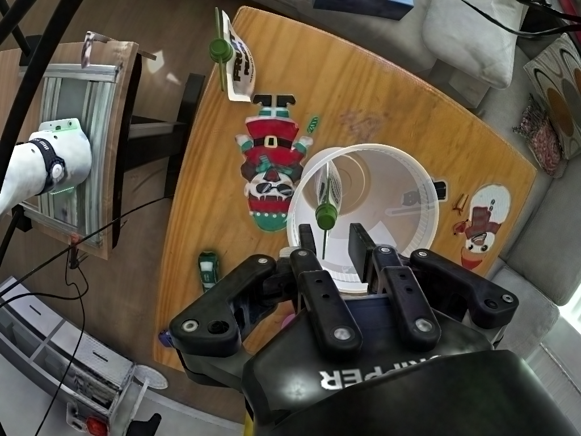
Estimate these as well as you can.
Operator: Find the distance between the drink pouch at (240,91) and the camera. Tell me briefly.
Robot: Around 205 millimetres.
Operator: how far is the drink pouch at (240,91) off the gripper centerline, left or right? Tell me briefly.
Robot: 64 millimetres to the left.
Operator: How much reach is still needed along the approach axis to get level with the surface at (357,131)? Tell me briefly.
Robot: Approximately 156 millimetres.
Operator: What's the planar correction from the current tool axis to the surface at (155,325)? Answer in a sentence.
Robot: I'd say 254 millimetres to the left and 244 millimetres down.
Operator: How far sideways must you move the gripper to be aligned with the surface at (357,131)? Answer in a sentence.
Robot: My estimate is 58 millimetres to the right.
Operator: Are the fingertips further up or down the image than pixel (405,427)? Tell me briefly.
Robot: In the image, the fingertips appear further up.
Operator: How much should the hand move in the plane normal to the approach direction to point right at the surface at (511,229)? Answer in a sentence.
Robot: To line the gripper up with the surface at (511,229) in its own frame, it should move 350 millimetres to the right and 66 millimetres down.
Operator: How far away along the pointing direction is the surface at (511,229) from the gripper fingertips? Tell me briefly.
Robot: Roughly 149 millimetres.
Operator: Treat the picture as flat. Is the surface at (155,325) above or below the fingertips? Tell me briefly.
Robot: The surface at (155,325) appears below the fingertips in the picture.
